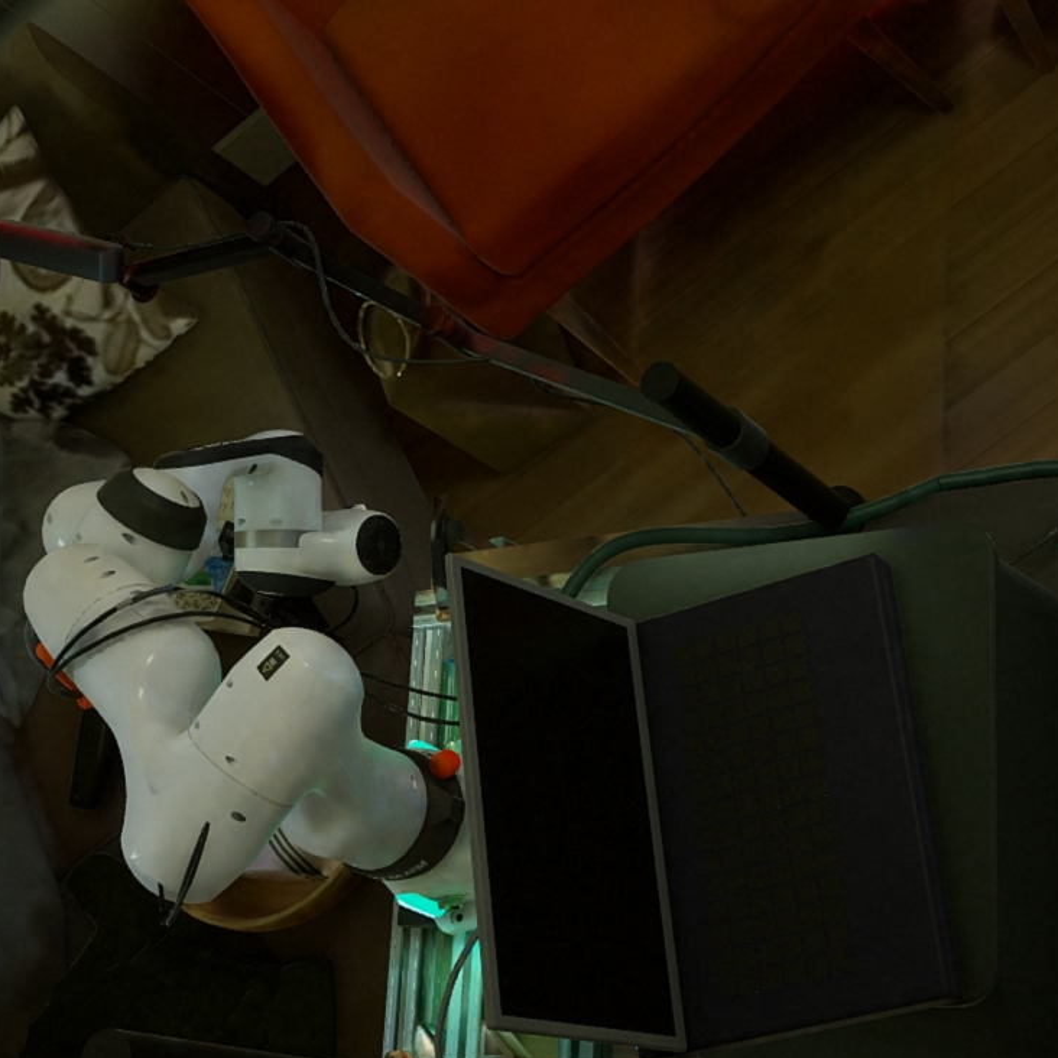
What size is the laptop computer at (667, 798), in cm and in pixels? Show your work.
Physical size ≈ 36.2 cm
Endpoints: (468, 816), (926, 776)
Apparent size = √((926 − 468)² + (816 − 776)²) = 460 px
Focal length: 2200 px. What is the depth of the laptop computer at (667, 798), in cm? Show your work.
Distance from the camera = focal length × physical size ÷ apparent size = 2200 × 36.2 ÷ 460 = 173.1 cm
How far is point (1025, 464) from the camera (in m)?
2.047
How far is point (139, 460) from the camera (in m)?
2.941
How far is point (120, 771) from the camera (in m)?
2.801
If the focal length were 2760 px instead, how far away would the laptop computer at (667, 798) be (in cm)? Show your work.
Distance from the camera = focal length × physical size ÷ apparent size = 2760 × 36.2 ÷ 460 = 217.2 cm
